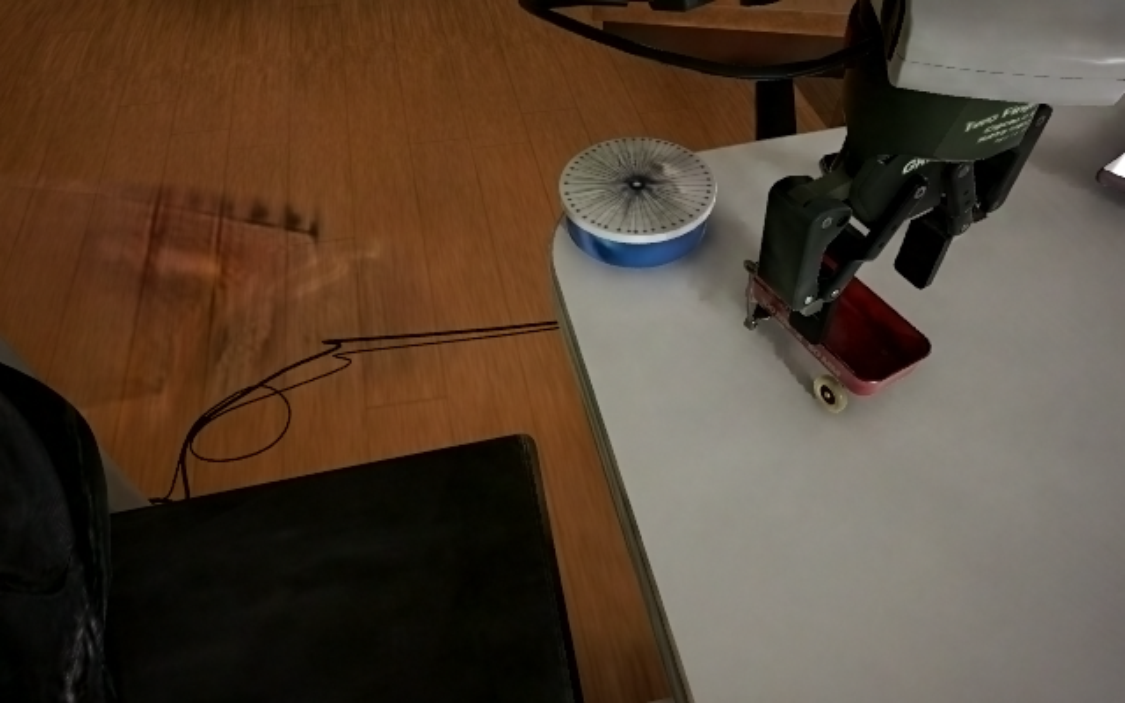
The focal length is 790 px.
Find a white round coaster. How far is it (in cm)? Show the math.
Location: (667, 180)
Opposite edges: (558, 190), (716, 190)
Size in the image = 716 - 558 = 158 px
Physical size ≈ 10.2 cm
Distance from the camera = focal length · physical size / size in the image = 790 · 10.2 / 158 = 51.0 cm
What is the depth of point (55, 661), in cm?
50.6
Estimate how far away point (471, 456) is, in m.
0.68
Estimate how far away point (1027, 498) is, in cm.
39.9
